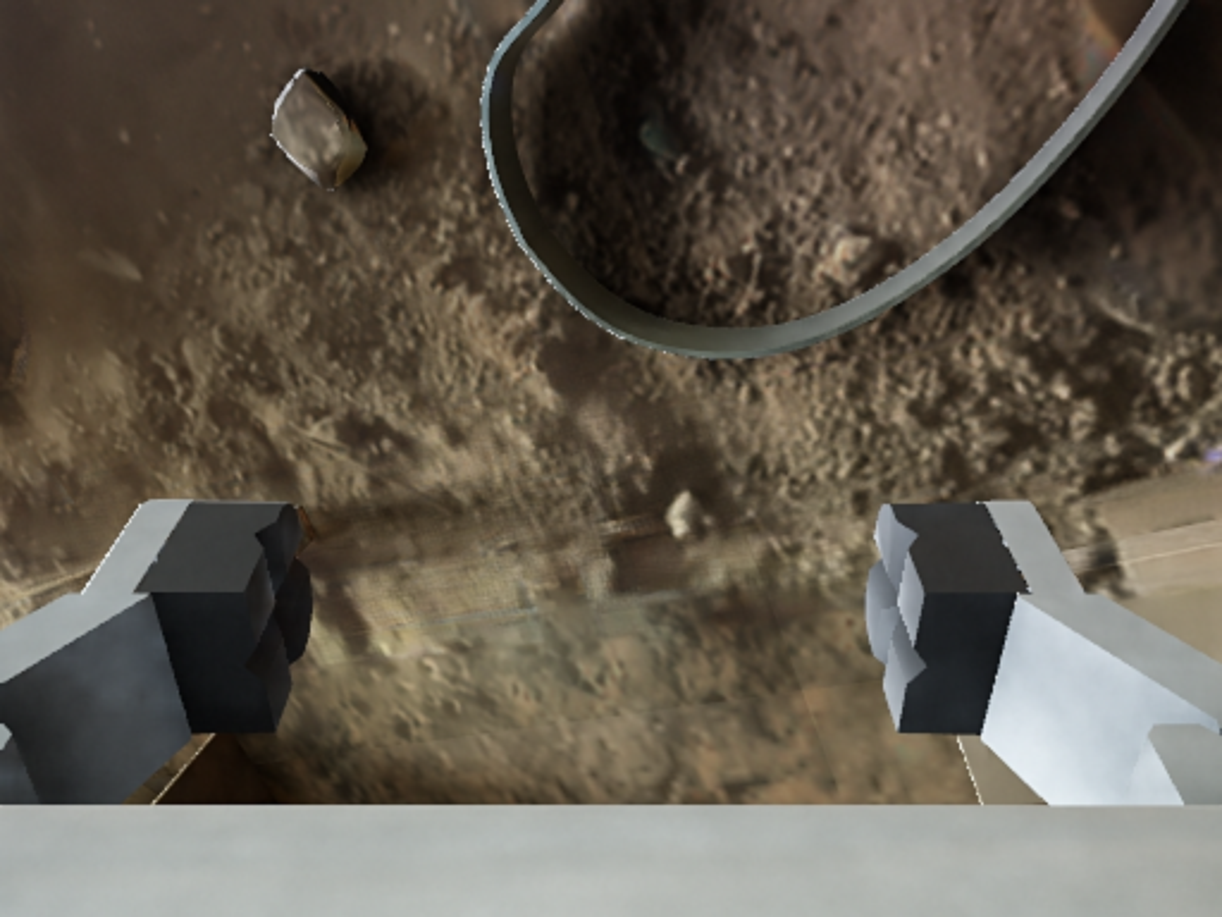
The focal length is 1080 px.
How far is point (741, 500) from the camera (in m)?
0.445
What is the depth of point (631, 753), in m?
0.523
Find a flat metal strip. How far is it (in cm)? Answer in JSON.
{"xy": [495, 144], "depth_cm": 38.1}
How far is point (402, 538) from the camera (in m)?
0.496
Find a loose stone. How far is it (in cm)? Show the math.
Pixel: (306, 122)
Edges: (291, 157), (346, 102)
Apparent size = √((346 − 291)² + (157 − 102)²) = 78 px
Real size ≈ 3.0 cm
Distance from the camera = focal length × real size ÷ apparent size = 1080 × 3.0 ÷ 78 = 41.5 cm
